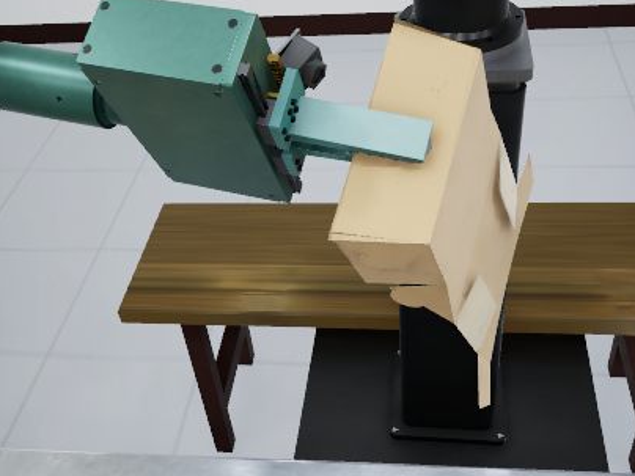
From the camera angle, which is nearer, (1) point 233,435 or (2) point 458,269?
(2) point 458,269

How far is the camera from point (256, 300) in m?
1.38

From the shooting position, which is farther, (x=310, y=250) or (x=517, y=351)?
(x=310, y=250)

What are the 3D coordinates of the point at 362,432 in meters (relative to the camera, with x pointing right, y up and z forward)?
(0.070, -0.307, 1.226)

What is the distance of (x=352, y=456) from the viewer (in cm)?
119.4

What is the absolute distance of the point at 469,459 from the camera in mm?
1174

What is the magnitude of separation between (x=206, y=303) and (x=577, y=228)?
698 millimetres

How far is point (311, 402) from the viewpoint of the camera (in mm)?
1279

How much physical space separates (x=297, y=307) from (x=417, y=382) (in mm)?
295

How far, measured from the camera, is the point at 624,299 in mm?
1306

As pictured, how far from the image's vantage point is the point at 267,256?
4.812 ft

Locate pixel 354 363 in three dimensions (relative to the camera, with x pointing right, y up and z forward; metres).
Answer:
(0.063, -0.216, 1.336)

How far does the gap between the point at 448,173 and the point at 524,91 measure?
44.6 centimetres

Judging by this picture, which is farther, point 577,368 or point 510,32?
point 577,368

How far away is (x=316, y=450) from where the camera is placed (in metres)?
1.21

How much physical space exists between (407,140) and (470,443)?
87.4 centimetres

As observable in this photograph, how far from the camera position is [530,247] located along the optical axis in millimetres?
1424
